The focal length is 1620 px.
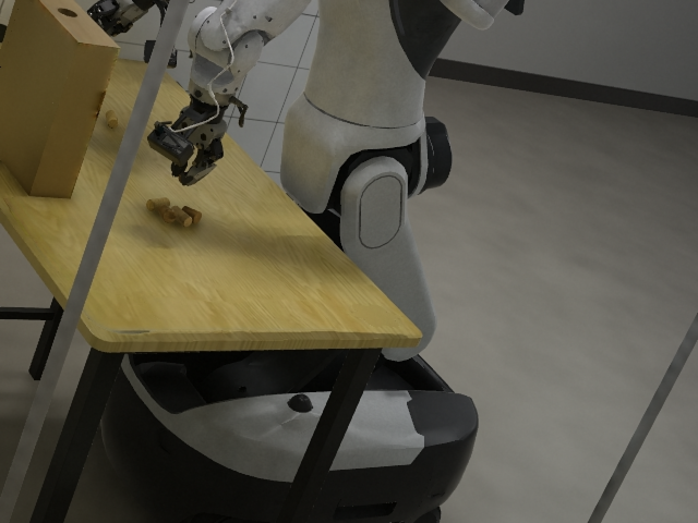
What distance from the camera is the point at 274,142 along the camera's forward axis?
3574 millimetres

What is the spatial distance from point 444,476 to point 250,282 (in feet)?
2.86

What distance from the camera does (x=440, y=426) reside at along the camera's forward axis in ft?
10.64

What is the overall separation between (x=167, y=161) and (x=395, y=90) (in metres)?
0.42

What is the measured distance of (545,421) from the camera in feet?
13.86

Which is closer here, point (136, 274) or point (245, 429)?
point (136, 274)

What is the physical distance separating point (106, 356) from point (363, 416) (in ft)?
3.06

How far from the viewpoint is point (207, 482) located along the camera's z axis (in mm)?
3020

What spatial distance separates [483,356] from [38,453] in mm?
1538

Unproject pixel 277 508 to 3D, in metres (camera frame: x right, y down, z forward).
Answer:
(-0.134, 0.463, 3.043)

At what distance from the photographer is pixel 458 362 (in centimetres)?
434.4

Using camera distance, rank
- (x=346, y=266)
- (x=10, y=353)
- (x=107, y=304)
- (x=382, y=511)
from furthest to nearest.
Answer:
(x=10, y=353), (x=382, y=511), (x=346, y=266), (x=107, y=304)

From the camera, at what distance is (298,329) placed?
2480 mm

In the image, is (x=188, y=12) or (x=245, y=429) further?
(x=188, y=12)

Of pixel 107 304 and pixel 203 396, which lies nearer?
pixel 107 304

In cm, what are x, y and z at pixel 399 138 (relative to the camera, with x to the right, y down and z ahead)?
(9.1, -22.1, 292.9)

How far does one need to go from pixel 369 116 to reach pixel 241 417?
61.2 centimetres

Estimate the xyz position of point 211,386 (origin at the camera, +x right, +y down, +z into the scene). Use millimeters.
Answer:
(-280, 254, 3298)

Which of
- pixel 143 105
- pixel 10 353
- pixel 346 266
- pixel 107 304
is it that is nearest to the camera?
pixel 143 105

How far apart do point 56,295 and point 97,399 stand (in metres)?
0.16

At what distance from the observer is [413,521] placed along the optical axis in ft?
10.77

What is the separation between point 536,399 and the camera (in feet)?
14.17

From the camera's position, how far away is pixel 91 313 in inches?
90.09
